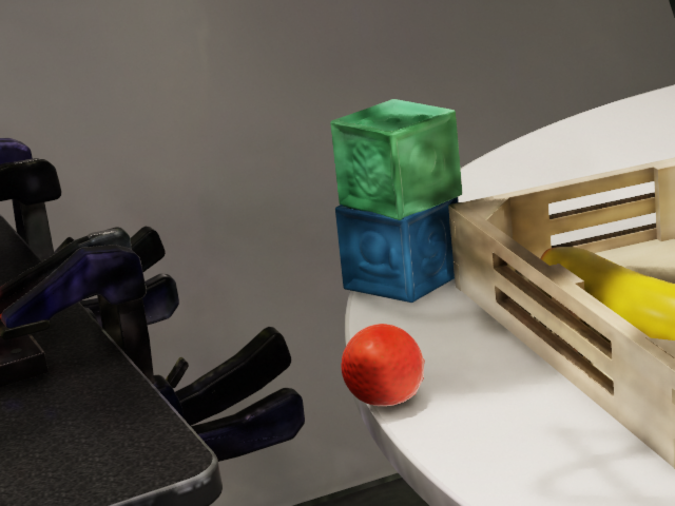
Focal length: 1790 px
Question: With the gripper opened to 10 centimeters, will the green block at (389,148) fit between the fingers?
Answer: Yes

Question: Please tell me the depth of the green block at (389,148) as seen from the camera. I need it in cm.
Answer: 103.9 centimeters

